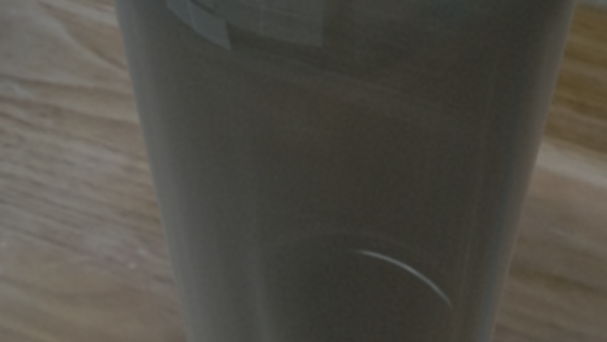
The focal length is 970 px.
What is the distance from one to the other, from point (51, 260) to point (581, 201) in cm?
14.1

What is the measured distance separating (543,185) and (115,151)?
11.9cm

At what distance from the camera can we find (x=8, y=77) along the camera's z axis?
0.961 feet

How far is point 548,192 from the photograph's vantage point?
26.2cm

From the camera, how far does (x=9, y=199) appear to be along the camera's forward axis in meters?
0.264

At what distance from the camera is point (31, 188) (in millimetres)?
266

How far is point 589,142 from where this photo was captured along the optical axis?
0.895ft

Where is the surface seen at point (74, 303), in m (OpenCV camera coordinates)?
(-0.056, 0.033, 0.243)

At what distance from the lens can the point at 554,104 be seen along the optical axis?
282 mm

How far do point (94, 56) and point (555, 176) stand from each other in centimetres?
14.2

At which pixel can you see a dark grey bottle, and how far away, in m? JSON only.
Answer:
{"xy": [360, 174], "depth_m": 0.126}

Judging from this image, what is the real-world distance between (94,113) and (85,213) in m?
0.036

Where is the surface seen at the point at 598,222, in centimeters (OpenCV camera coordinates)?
(8.0, 1.4, 25.5)

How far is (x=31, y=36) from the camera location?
0.304 meters

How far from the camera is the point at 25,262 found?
25.1cm
